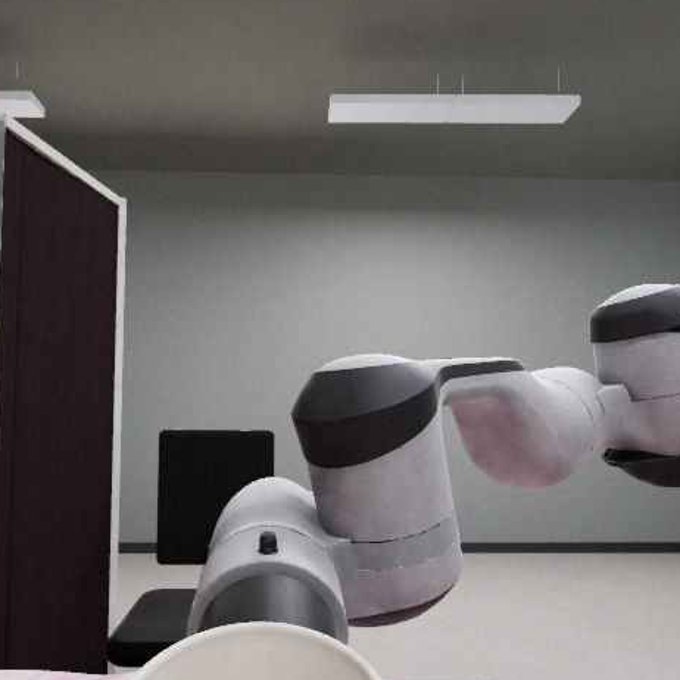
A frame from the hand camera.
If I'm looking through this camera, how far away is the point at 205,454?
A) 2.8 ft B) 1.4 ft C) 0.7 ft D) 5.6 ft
D
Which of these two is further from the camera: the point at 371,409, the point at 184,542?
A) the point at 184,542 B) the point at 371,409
A
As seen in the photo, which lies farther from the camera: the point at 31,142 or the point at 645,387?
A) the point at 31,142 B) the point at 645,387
A
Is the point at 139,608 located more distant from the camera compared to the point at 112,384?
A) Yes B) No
B
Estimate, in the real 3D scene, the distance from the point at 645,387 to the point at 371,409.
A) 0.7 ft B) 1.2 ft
B
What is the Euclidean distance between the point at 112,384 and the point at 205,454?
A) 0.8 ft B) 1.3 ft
B
